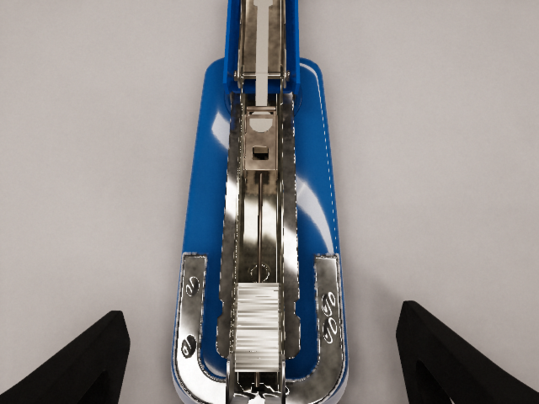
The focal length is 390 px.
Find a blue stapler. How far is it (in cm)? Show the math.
Position in the image: (246, 179)
Endpoints: (186, 202), (336, 202)
Apparent span = 336 - 186 = 150 px
Physical span ≈ 5.4 cm
Distance from the camera = focal length · physical span / apparent span = 390 · 5.4 / 150 = 14.0 cm
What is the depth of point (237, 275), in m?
0.115
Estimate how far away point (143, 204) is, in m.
0.154
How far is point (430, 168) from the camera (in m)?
0.158
